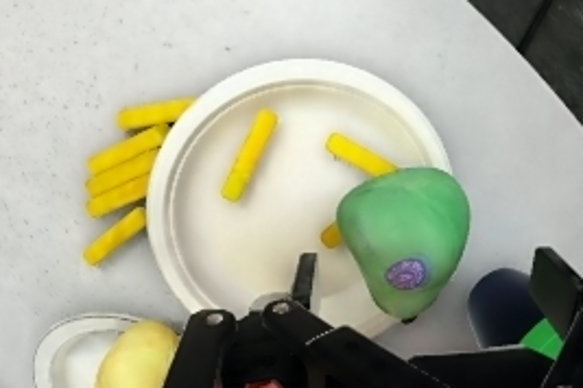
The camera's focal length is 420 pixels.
Q: the green toy pear broader than 10 centimeters
A: nope
Q: What's the camera depth reading for the toy fry at (376, 164)?
A: The toy fry at (376, 164) has a depth from the camera of 23.1 centimeters.
Q: distance camera the green toy pear
A: Looking through the camera, the green toy pear is about 18.5 centimeters away.
